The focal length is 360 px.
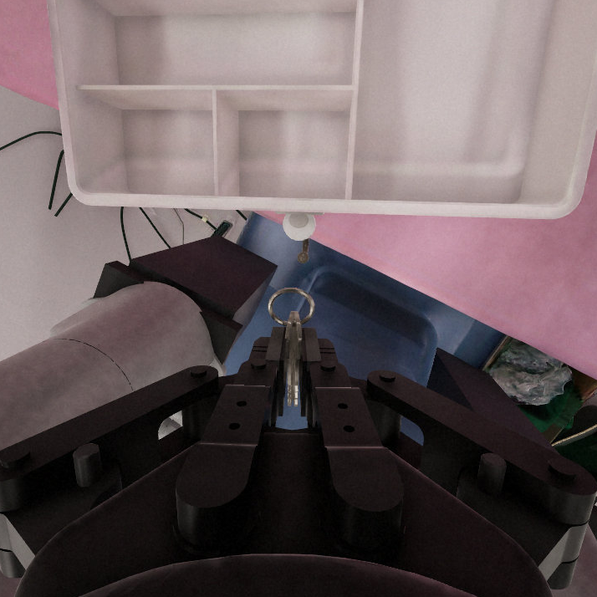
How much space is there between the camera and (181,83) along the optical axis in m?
0.18

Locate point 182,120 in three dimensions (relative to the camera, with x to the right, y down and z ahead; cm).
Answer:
(-6.0, -9.2, 18.7)

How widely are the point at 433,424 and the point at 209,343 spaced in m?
0.35

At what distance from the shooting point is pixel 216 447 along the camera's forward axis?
0.07 m

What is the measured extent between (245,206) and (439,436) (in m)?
0.11

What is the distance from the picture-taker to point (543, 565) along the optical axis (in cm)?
6.7

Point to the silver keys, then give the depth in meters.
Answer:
[292,336], 0.153 meters

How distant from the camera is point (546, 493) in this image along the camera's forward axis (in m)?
0.07

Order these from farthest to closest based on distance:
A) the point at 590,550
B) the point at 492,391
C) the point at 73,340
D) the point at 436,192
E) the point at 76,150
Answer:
the point at 492,391 → the point at 590,550 → the point at 73,340 → the point at 436,192 → the point at 76,150

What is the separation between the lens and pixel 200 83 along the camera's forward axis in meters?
0.18

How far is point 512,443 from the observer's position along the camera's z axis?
0.09 m

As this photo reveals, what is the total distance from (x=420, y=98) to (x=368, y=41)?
36 mm

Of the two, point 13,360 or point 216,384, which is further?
point 13,360

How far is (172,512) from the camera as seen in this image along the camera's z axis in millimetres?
66

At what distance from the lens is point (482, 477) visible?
8.0cm

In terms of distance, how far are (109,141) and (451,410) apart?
192 mm

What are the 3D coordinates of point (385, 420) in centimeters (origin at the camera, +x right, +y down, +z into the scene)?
(2.7, 3.7, 11.1)

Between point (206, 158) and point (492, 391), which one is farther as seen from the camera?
point (492, 391)
